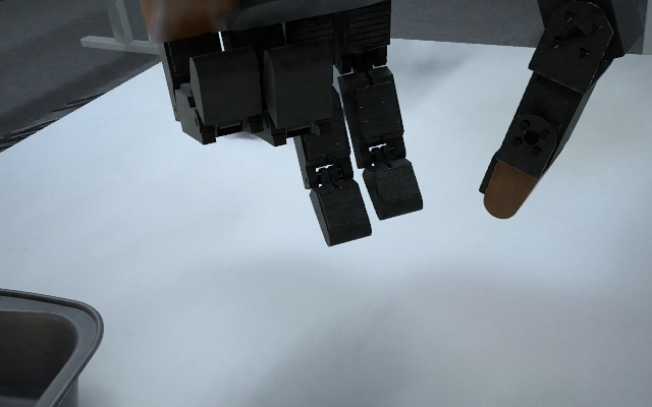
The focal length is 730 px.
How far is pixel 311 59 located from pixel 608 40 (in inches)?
4.13

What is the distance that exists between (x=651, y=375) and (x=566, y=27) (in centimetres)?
23.0

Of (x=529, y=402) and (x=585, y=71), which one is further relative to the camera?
(x=529, y=402)

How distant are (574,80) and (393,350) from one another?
22.6 centimetres

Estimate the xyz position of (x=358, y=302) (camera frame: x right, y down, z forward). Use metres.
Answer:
(0.021, 0.066, 0.484)

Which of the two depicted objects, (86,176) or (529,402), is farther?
(86,176)

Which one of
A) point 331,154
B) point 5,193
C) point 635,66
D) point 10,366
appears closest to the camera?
point 331,154

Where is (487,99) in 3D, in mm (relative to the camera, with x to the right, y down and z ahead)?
(164, -106, 737)

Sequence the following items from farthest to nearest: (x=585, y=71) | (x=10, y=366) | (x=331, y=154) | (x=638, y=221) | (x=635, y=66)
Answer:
(x=635, y=66)
(x=638, y=221)
(x=10, y=366)
(x=331, y=154)
(x=585, y=71)

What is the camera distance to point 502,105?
2.363 ft

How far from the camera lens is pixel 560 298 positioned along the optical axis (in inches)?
18.22

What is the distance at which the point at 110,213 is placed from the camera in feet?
2.067

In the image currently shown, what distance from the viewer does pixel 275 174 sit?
25.74 inches

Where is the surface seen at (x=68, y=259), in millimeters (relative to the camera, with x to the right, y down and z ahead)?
(-203, 45, 573)

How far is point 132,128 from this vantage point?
2.571 ft

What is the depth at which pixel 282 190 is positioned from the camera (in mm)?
627

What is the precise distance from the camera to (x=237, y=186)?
2.109 feet

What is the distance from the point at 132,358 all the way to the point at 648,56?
2.040ft

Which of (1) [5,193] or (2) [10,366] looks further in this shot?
(1) [5,193]

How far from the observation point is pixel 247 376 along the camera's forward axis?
0.437 metres

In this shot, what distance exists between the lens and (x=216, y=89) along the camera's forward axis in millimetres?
267

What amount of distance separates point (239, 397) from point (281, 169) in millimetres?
278

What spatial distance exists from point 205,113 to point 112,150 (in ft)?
1.649
